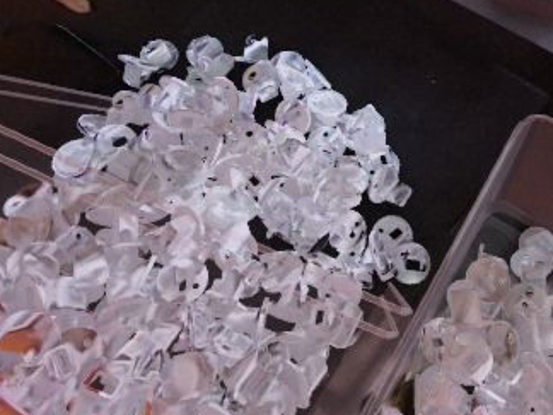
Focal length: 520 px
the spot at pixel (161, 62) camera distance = 19.1 in
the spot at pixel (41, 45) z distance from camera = 19.8 in
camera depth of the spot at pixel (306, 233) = 15.9 in
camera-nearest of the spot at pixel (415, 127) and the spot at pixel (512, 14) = the spot at pixel (415, 127)
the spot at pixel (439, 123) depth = 17.8 in
